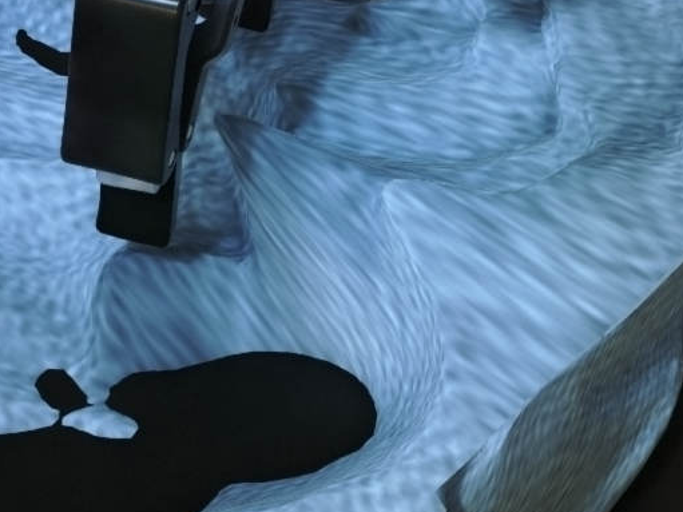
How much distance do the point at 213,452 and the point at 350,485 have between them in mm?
46

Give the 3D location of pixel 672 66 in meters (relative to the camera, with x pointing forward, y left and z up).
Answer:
(0.864, -0.099, 0.057)

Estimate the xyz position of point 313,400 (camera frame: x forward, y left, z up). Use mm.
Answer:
(800, 8, -40)

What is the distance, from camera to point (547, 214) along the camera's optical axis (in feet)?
2.625

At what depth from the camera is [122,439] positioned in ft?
2.599

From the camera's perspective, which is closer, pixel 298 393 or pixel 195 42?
pixel 195 42

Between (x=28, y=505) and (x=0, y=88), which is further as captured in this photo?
(x=0, y=88)

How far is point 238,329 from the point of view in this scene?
0.808 metres

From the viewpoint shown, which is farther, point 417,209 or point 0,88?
point 0,88

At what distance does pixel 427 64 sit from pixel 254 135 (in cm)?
9.0

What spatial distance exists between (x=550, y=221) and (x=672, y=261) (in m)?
0.038

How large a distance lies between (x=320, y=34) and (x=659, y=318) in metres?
0.150

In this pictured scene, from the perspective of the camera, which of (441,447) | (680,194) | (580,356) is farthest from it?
(680,194)

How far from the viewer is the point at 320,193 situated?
0.786 metres

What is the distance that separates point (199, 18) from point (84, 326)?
11.2 centimetres

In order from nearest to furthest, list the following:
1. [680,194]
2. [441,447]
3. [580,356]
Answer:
[580,356] < [441,447] < [680,194]

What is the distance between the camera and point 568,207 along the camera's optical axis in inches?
31.62

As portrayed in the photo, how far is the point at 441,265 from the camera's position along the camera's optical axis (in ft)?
2.572

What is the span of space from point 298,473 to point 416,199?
8.1 centimetres

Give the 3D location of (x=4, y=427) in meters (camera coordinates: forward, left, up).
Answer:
(0.793, 0.092, -0.047)

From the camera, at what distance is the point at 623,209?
810 millimetres

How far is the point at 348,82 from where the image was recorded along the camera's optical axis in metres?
0.831

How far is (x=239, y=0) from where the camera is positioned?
2.432 ft
